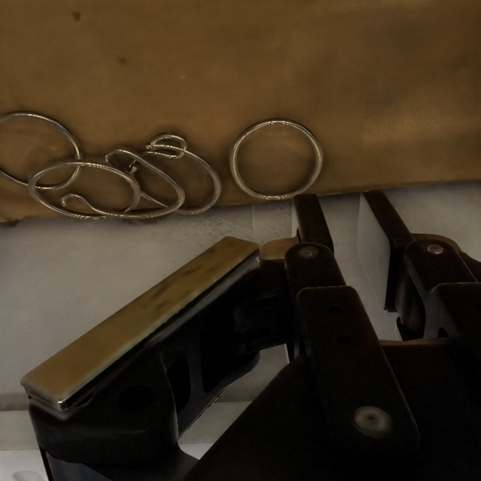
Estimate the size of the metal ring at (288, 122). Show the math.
True size ≈ 3.4 cm
Edge pixels: (230, 158), (322, 158)
Apparent size = 322 - 230 = 92 px
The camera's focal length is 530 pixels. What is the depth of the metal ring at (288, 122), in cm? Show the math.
Depth = focal length × true size / apparent size = 530 × 3.4 / 92 = 19.6 cm
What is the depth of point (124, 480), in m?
0.08
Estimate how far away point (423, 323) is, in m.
0.13
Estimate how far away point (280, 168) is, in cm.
19.8
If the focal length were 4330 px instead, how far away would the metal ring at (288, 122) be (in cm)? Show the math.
Depth = focal length × true size / apparent size = 4330 × 3.4 / 92 = 160.0 cm
